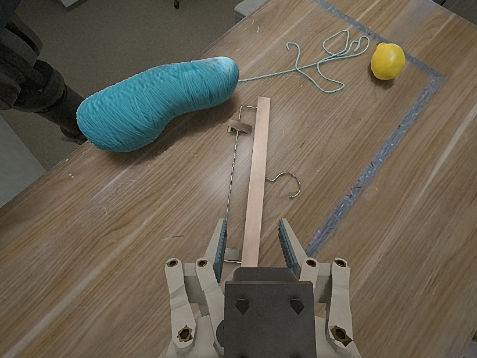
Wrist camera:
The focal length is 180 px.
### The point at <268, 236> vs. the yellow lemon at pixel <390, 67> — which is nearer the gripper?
The point at <268, 236>.

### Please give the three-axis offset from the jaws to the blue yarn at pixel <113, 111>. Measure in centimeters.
Left by 20.8 centimetres / up by 11.5 centimetres / forward by 13.1 centimetres.

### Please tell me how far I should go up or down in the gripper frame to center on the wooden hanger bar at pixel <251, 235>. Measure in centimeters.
Down by 9.0 centimetres.

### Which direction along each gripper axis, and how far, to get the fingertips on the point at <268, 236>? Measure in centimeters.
Right by 3.5 centimetres / down by 10.1 centimetres / forward by 12.3 centimetres.

